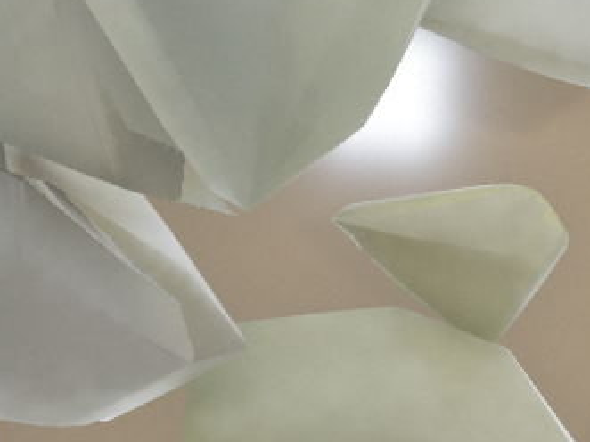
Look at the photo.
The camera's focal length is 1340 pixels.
The range from the camera to the spot at x=34, y=337 is 107 millimetres.
From the viewpoint of this photo, the spot at x=553, y=255 is 113 millimetres away.
The camera sees the spot at x=118, y=220 at a depth of 112 millimetres.
